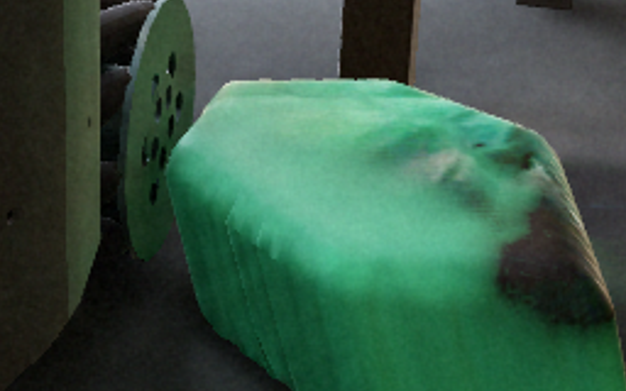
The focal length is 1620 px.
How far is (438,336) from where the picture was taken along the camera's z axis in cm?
67.1

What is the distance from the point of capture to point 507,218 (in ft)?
2.30

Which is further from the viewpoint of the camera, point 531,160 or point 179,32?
point 179,32

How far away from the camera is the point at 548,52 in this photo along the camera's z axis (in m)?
1.18

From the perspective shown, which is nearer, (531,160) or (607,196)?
(531,160)

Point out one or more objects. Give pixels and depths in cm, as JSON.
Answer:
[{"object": "green bag", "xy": [350, 201], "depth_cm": 72.0}]

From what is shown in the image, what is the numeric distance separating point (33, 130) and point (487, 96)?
52.9 centimetres

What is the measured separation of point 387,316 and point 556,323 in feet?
0.23

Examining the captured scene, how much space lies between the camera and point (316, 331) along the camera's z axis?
69.5cm

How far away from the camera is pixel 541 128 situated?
1.04 m

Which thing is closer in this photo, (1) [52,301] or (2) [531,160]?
(1) [52,301]

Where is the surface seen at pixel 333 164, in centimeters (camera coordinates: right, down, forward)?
(1.0, -1.4, 74.9)

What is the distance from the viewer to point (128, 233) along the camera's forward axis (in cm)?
77.4

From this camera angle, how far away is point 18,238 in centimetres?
61.8

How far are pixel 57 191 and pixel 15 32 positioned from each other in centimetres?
8.3

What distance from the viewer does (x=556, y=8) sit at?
1272 millimetres

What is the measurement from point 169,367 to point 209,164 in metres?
0.10

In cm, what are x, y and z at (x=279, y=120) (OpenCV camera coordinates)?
(-1.6, -3.6, 78.9)
